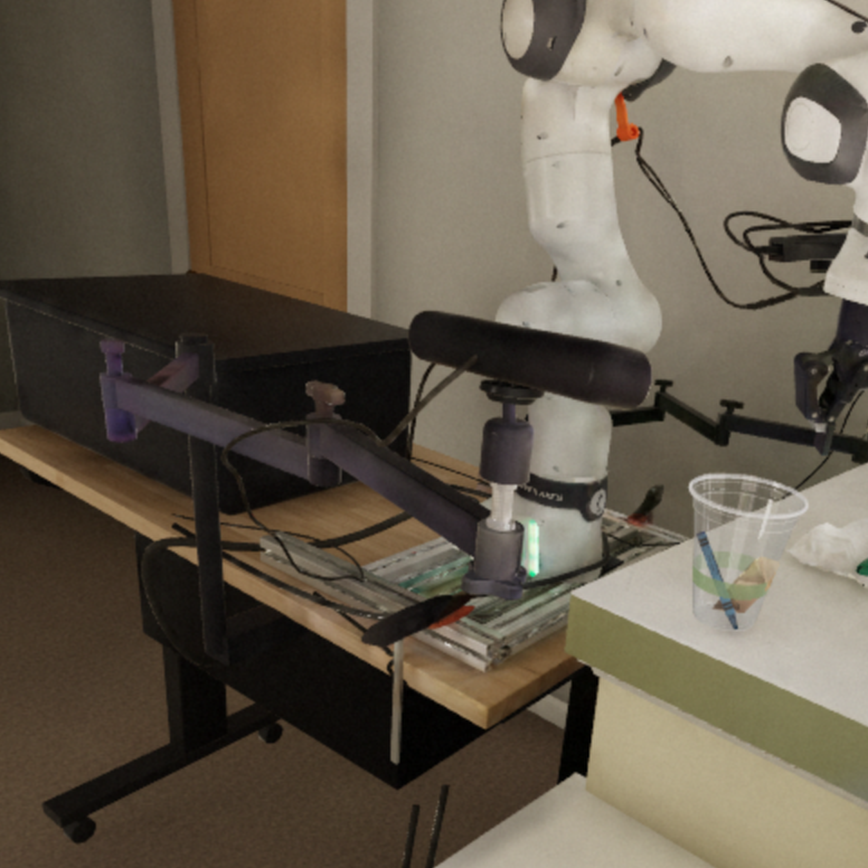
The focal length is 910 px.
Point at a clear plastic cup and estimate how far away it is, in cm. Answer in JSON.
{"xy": [754, 527], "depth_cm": 68.2}
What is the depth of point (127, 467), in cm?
152.1
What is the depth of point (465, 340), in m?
0.473
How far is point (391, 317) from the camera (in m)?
2.523
